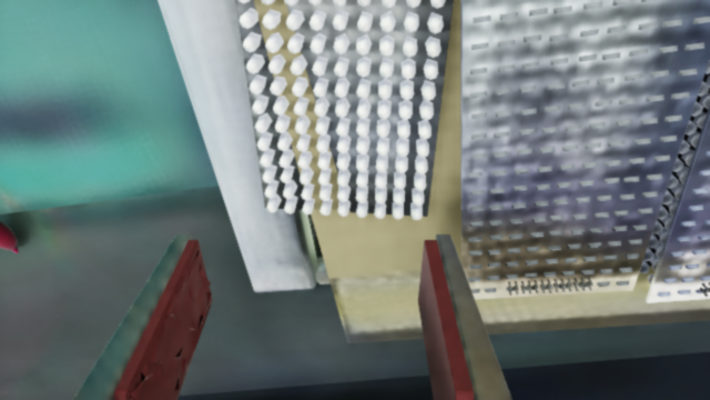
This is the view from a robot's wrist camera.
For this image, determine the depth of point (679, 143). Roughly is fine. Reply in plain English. I'd estimate 14 centimeters.
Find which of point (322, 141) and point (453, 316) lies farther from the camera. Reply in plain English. Point (322, 141) is more distant.
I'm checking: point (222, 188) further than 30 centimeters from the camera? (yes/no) no
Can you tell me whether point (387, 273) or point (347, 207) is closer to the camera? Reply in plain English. Point (347, 207) sits closer.
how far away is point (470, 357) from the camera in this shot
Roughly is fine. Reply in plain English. Depth: 8 centimeters.
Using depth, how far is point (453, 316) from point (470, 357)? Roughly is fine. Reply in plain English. About 1 centimeter.
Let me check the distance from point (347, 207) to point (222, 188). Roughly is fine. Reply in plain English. 6 centimeters or so.
